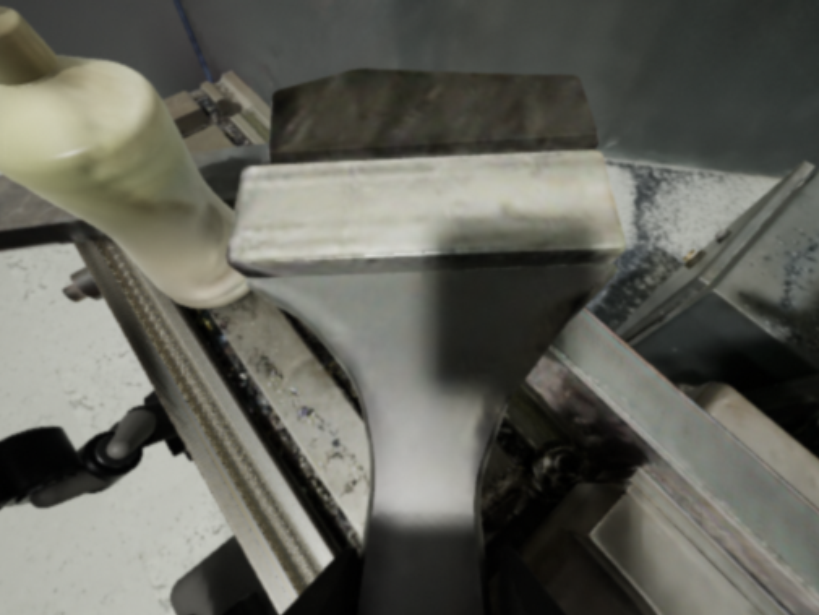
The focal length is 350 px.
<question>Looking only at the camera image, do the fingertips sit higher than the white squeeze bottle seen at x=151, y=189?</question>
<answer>No.</answer>
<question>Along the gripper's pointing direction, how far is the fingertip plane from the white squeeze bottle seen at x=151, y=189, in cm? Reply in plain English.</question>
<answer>The along-axis distance from the fingertips to the white squeeze bottle seen at x=151, y=189 works out to 13.4 cm.</answer>
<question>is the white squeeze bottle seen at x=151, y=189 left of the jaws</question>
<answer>Yes.</answer>
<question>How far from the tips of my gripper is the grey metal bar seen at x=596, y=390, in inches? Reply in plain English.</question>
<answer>From the end effector fingertips to the grey metal bar seen at x=596, y=390 it is 3.7 in.</answer>
